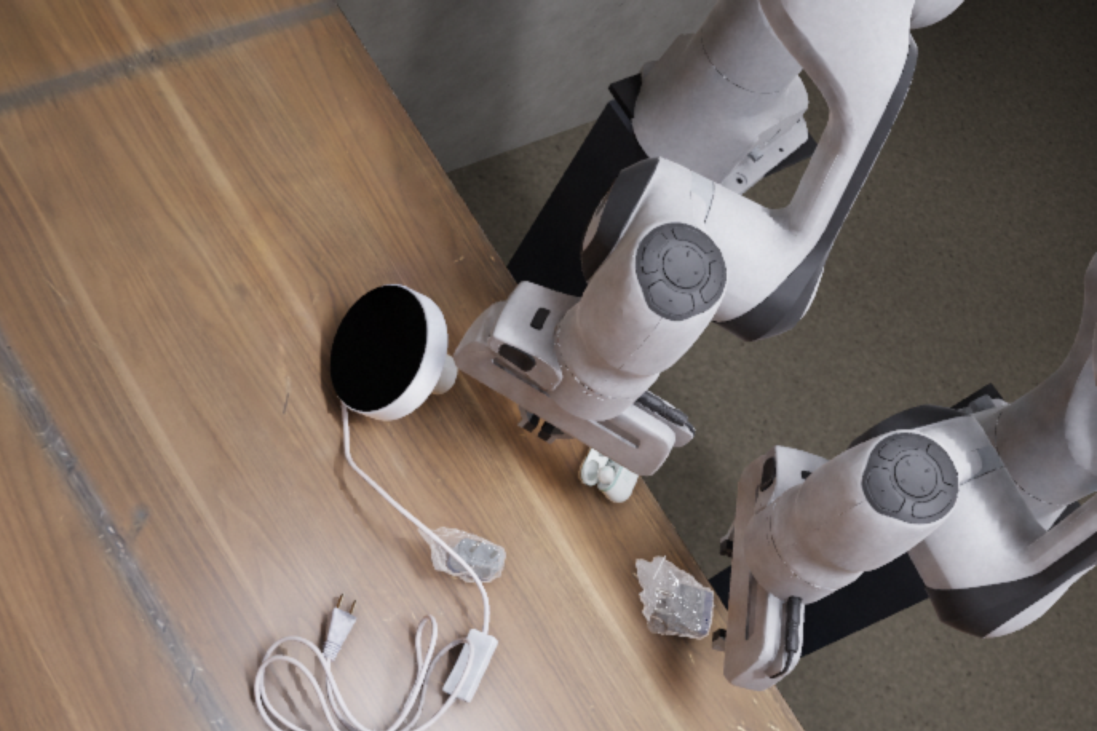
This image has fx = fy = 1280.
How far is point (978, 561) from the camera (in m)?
0.948
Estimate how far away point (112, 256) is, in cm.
116.4
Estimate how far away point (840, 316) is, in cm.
256.1
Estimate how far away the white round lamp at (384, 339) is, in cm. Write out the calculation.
True span ≈ 12.3 cm
Edges: (372, 288), (404, 416)
Apparent span = sqrt((404 - 372)^2 + (416 - 288)^2) = 132 px
Depth = focal length * true span / apparent span = 1280 * 12.3 / 132 = 119.3 cm
